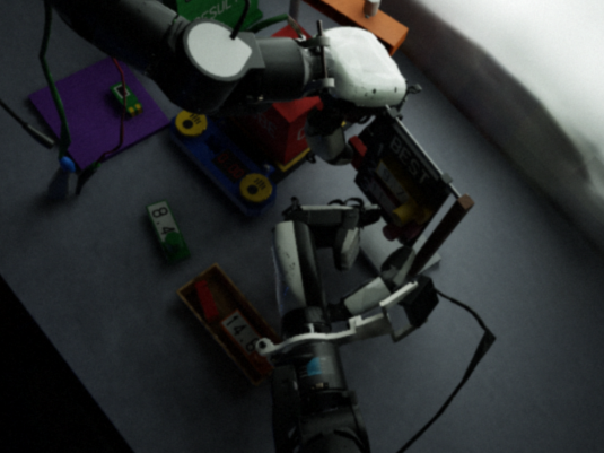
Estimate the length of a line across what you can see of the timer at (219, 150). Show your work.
Actual size ≈ 16.3 cm
Opposite edges: (180, 111), (274, 205)
Size in the image = √((274 − 180)² + (205 − 111)²) = 133 px
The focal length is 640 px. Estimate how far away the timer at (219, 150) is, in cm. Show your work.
Depth = focal length × actual size / size in the image = 640 × 16.3 / 133 = 78.4 cm
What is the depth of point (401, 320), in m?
0.772
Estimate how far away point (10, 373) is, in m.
1.167
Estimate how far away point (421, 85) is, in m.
0.897
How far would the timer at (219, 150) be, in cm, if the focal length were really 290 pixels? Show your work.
Depth = focal length × actual size / size in the image = 290 × 16.3 / 133 = 35.5 cm
